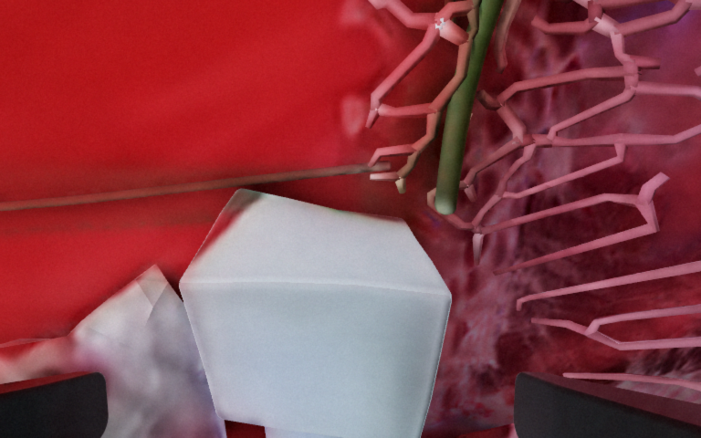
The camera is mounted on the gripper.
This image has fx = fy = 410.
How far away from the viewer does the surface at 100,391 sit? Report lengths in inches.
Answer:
It's roughly 2.7 in from the lens.
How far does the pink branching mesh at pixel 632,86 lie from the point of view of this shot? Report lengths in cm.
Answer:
Its depth is about 8.3 cm.
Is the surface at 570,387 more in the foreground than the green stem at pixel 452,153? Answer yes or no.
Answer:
yes
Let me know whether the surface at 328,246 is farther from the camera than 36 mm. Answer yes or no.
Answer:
yes
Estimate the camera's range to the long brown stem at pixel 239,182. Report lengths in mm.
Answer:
It's about 110 mm away.
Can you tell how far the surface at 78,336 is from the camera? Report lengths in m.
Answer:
Approximately 0.128 m.
